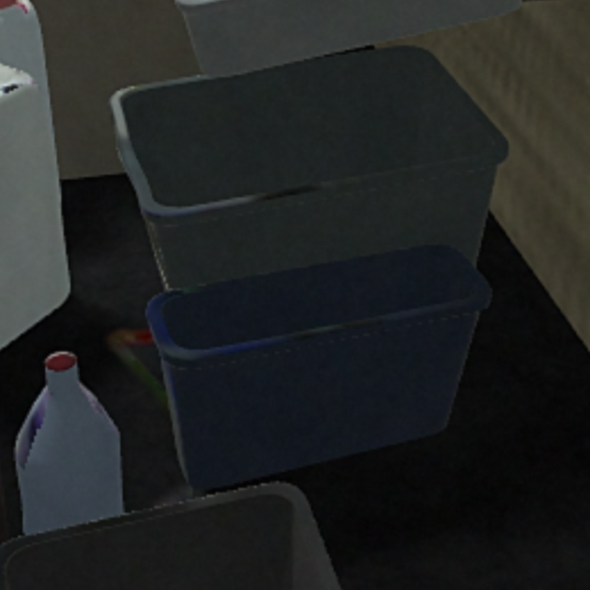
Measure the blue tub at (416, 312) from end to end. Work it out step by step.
Physical size ≈ 39.7 cm
Edge pixels: (168, 394), (476, 325)
Apparent size = √((476 - 168)² + (394 - 325)²) = 316 px
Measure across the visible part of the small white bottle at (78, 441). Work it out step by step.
Physical size ≈ 11.5 cm
Edge pixels: (16, 445), (120, 439)
Apparent size = √((120 - 16)² + (445 - 439)²) = 104 px
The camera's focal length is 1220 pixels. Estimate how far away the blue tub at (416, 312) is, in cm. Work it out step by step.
Depth = focal length · physical size / apparent size = 1220 · 39.7 / 316 = 153.3 cm
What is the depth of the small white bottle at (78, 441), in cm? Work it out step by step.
Depth = focal length · physical size / apparent size = 1220 · 11.5 / 104 = 134.9 cm
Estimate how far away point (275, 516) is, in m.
1.30
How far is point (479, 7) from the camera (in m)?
1.60
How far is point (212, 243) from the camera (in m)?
1.55
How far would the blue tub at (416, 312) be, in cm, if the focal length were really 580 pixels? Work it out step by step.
Depth = focal length · physical size / apparent size = 580 · 39.7 / 316 = 72.9 cm
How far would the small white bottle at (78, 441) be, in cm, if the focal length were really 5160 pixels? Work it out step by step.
Depth = focal length · physical size / apparent size = 5160 · 11.5 / 104 = 570.6 cm
